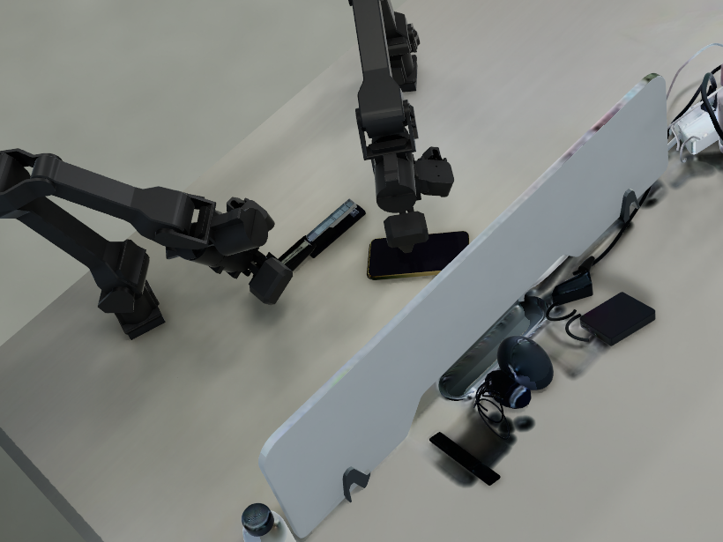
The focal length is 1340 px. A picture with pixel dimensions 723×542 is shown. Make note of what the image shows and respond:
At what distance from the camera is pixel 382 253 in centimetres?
212.0

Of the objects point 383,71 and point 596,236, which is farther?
point 596,236

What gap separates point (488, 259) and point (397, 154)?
0.669ft

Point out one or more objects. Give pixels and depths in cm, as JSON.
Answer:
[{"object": "flat black adapter", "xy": [623, 321], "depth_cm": 195.0}, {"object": "black stapler", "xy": [338, 228], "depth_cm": 216.8}, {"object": "grey desk partition", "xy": [624, 162], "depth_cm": 197.2}, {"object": "black mouse", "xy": [523, 369], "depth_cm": 192.7}]

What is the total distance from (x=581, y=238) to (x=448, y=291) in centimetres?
30.8

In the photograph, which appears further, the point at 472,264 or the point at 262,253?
the point at 262,253

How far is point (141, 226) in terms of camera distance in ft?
6.194

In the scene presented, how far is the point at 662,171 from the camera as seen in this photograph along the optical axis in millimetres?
2082

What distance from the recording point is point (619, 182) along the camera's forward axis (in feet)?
6.546

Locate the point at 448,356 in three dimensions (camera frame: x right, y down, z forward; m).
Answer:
(0.123, 0.121, 1.894)

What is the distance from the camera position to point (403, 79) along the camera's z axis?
90.03 inches

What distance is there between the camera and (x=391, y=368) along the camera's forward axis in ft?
5.881

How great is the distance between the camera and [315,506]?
1.845 meters

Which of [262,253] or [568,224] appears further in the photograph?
[262,253]

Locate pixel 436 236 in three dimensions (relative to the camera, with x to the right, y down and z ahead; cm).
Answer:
(12.0, -5.5, 211.7)

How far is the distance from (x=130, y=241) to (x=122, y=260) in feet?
0.129

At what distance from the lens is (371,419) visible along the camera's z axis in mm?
1829

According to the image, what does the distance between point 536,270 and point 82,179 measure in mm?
662
